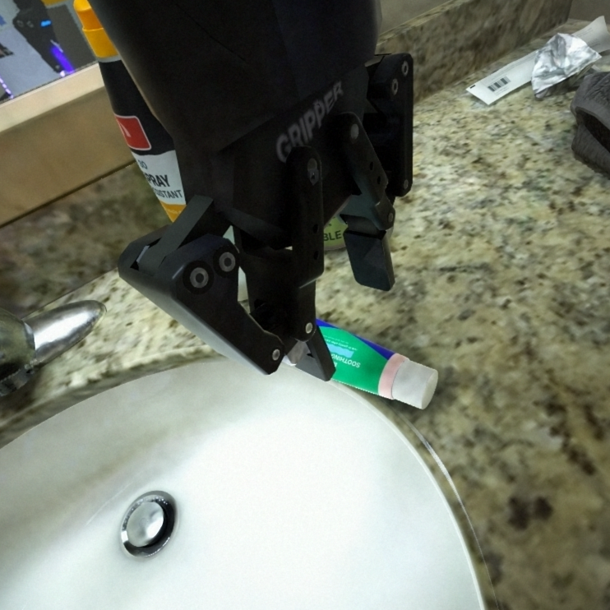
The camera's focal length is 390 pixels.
[request] Can you tell how far the white packet seen at (517, 75) is from the camera?
[reply] 419 mm
[request] What's the depth of the drain stopper seen at (140, 530) in this frame?
[reply] 350 mm
[request] I want to know how far the faucet seen at (38, 335) is from the camera.
[reply] 306 mm
[request] Which one's further back, the point at (439, 519) or the point at (569, 563)?
[reply] the point at (439, 519)
[request] What's the distance to the point at (360, 31) from the camera position?
[reply] 91 mm
[request] How far away from the viewer does the point at (553, 258) sit?
[reply] 270 mm
